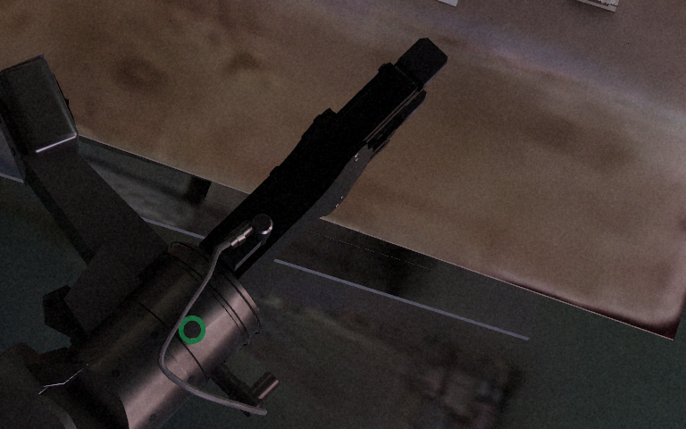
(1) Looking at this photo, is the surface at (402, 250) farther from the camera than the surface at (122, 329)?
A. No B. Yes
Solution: B
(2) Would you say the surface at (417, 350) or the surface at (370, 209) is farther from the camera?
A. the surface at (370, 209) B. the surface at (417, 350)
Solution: B
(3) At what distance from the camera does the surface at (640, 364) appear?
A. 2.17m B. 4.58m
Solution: A
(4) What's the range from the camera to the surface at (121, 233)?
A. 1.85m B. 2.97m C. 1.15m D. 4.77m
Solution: C
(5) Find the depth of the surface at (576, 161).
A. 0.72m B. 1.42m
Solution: B
